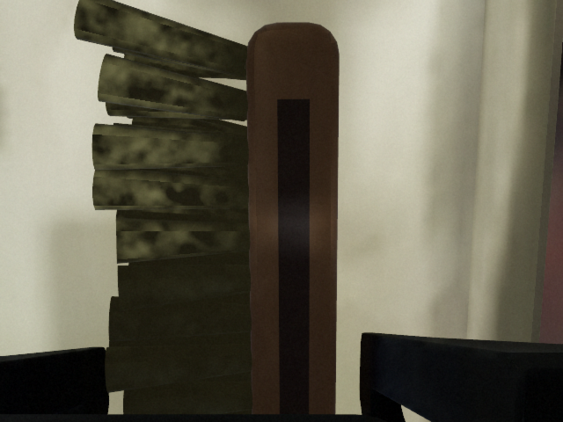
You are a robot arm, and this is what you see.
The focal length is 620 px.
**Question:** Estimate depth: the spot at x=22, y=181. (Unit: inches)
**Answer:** approx. 5 inches

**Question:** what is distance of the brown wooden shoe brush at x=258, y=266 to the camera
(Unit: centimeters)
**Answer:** approx. 10 centimeters

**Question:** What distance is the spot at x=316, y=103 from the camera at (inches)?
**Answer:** approx. 4 inches

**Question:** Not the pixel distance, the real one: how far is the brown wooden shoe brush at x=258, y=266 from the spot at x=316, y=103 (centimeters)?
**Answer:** approx. 3 centimeters

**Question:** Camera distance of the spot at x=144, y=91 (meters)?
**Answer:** approx. 0.10 meters

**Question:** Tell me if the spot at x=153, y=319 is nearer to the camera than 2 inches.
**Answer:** no

